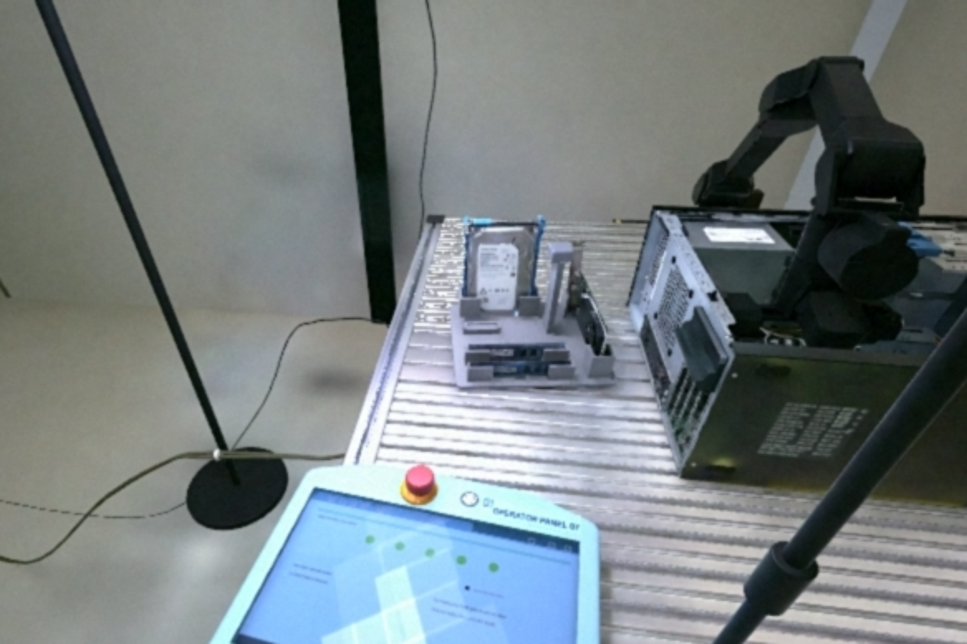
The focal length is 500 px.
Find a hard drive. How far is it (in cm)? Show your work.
Pixel: (502, 267)
Edges: (505, 222), (505, 311)
Span in the image = 311 - 222 = 89 px
Real span: about 14.2 cm
Depth = focal length * real span / span in the image = 500 * 14.2 / 89 = 79.8 cm
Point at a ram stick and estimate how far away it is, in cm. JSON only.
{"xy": [534, 366], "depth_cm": 66.6}
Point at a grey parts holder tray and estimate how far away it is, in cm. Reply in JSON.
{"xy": [467, 330], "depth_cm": 75.8}
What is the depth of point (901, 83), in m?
1.463
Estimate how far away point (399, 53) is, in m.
1.600
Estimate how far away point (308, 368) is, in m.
1.995
